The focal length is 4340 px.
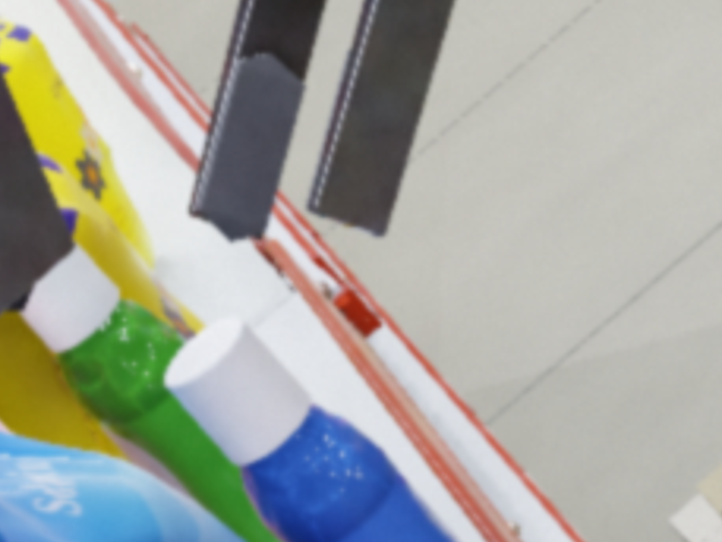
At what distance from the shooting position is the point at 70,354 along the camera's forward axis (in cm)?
146.6

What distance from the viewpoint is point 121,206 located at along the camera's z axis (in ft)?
6.160

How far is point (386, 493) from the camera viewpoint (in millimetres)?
1273

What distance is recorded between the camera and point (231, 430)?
1.277 m

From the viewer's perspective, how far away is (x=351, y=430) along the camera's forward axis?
4.220 ft

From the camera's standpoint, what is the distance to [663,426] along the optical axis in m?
3.218

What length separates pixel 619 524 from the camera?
3.142 metres

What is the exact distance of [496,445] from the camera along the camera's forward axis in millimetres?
3074
